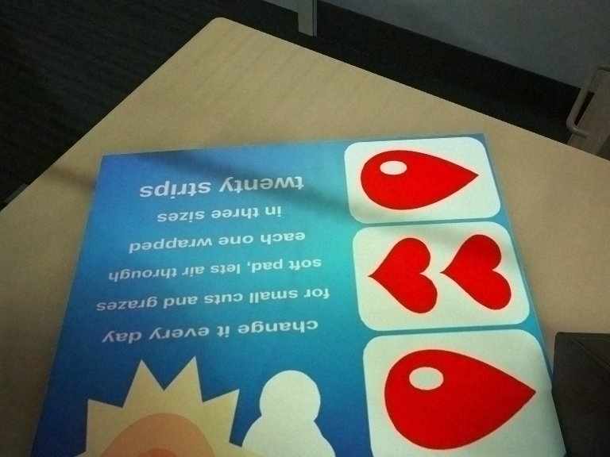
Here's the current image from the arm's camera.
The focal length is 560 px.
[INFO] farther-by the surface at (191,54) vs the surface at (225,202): 76 mm.
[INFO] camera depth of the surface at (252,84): 168 mm.
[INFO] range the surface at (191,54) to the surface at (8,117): 1223 mm.
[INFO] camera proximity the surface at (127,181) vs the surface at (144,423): The surface at (144,423).
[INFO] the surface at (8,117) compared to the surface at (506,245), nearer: The surface at (506,245).
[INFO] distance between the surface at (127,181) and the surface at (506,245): 69 mm.
